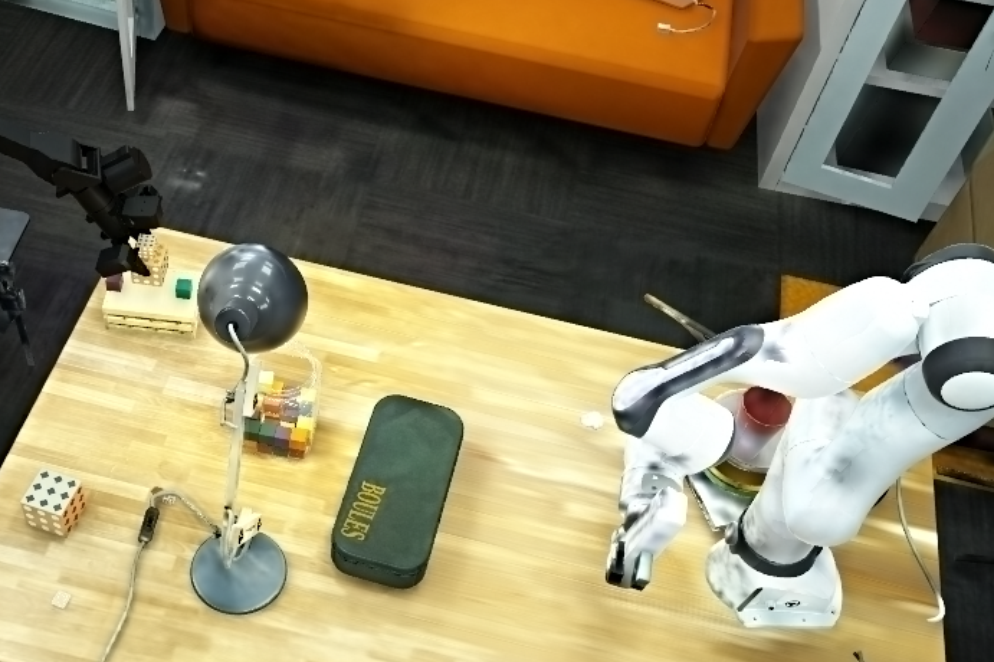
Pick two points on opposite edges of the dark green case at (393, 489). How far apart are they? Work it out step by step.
Physical size ≈ 15.8 cm
Edges: (349, 477), (444, 504)
Size in the image = √((444 - 349)² + (504 - 477)²) = 99 px
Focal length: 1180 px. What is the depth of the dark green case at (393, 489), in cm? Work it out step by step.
Distance = focal length · physical size / size in the image = 1180 · 15.8 / 99 = 188.3 cm
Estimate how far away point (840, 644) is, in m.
1.880
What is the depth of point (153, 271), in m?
2.025
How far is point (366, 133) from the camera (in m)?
3.586
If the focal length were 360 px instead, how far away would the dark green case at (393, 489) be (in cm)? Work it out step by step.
Distance = focal length · physical size / size in the image = 360 · 15.8 / 99 = 57.5 cm
